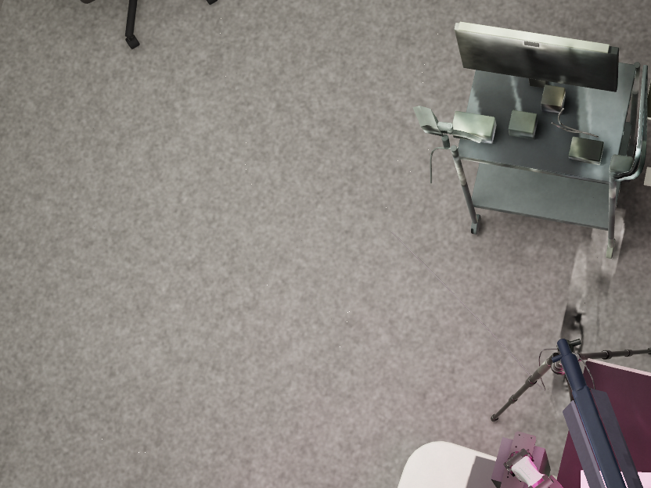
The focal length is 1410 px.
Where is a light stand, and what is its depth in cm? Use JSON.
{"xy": [590, 419], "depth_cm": 385.5}
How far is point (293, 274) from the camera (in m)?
5.60
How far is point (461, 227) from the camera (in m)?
5.55
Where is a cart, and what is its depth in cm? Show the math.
Pixel: (531, 100)
Edges: (416, 116), (645, 157)
Size in the image = √((645 − 416)² + (157 − 116)²) = 233 px
True size ≈ 75.3 cm
Distance from the camera = focal length × true size ÷ size in the image = 1410 × 75.3 ÷ 233 = 455.7 cm
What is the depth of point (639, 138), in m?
4.54
